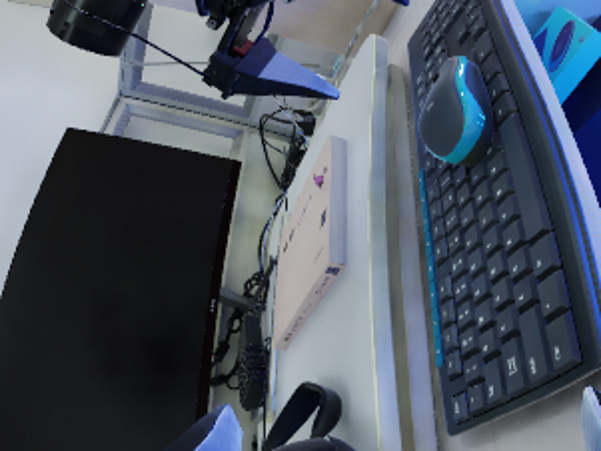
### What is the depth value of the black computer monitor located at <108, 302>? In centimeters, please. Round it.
Close to 66cm.

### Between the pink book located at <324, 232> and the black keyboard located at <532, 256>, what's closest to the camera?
The black keyboard sits closer.

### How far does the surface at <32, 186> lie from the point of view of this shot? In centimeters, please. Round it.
Around 89cm.

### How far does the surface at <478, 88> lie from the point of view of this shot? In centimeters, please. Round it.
Around 32cm.

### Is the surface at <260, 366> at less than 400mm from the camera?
No

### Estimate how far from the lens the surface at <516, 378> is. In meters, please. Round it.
Roughly 0.23m from the viewpoint.

